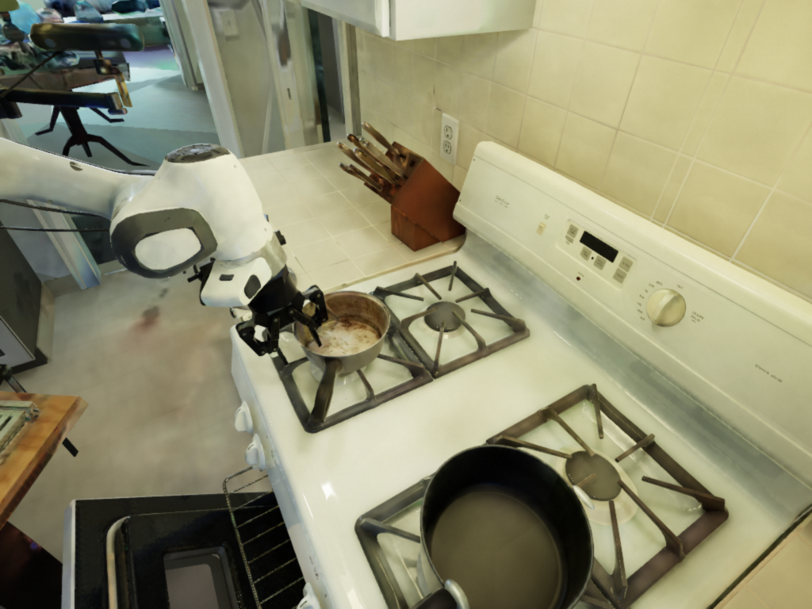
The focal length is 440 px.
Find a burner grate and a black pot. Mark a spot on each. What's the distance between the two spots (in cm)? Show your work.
Burner grate: at (365, 536), depth: about 56.3 cm
Black pot: at (469, 538), depth: about 53.8 cm
Gap in the image plane: about 12.9 cm
Depth gap = 56.3 - 53.8 = 2.5 cm
Straight-line distance = sqrt(gap in the image plane^2 + depth gap^2) = sqrt(12.9^2 + 2.5^2) = 13.1 cm
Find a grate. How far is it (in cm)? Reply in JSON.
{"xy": [652, 569], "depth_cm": 53.9}
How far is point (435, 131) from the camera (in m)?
1.186
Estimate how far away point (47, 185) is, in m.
0.527
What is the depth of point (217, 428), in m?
1.734
